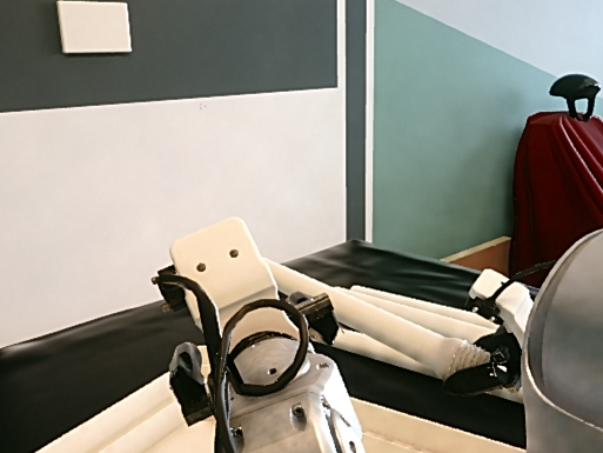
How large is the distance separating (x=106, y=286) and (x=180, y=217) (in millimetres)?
197

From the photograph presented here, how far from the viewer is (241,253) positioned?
34.4 centimetres

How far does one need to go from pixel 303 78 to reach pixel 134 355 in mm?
734

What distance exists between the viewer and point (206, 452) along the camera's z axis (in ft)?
2.190

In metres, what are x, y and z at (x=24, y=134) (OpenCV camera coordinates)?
(-0.450, -0.149, 0.974)

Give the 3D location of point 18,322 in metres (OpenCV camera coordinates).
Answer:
(-0.484, 0.165, 1.020)

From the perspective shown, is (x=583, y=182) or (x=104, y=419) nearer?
(x=104, y=419)

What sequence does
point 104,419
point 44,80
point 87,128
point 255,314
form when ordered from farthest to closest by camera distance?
point 87,128 > point 44,80 > point 104,419 > point 255,314

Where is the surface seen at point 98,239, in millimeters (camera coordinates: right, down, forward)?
(-369, 23, 1092)

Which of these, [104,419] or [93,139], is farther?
[93,139]

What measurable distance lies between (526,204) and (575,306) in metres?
1.867

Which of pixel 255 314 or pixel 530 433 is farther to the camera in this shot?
pixel 255 314

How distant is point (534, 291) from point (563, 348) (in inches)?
39.93

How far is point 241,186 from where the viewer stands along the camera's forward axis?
4.233 feet

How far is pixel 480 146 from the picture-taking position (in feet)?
6.132

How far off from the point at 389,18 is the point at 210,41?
1.728ft

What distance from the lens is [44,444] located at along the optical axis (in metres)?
0.690

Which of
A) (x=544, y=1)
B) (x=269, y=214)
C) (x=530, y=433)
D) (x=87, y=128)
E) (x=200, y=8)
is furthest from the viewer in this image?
(x=544, y=1)

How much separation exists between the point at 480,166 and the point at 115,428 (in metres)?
1.471

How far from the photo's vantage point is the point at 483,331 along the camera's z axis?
87.3cm

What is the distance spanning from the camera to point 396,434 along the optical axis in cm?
68.4

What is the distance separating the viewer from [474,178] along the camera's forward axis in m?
1.879

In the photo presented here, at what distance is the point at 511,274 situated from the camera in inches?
80.10
